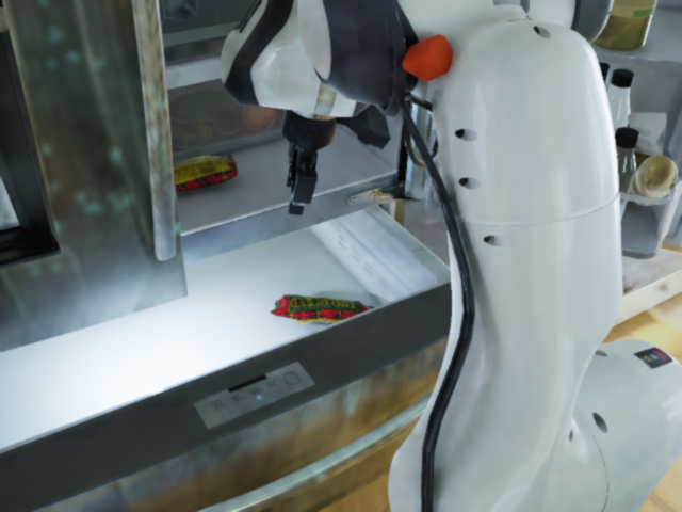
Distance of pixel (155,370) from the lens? 1181 mm
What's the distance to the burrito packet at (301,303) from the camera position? 1246 mm
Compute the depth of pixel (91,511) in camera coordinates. 840 mm
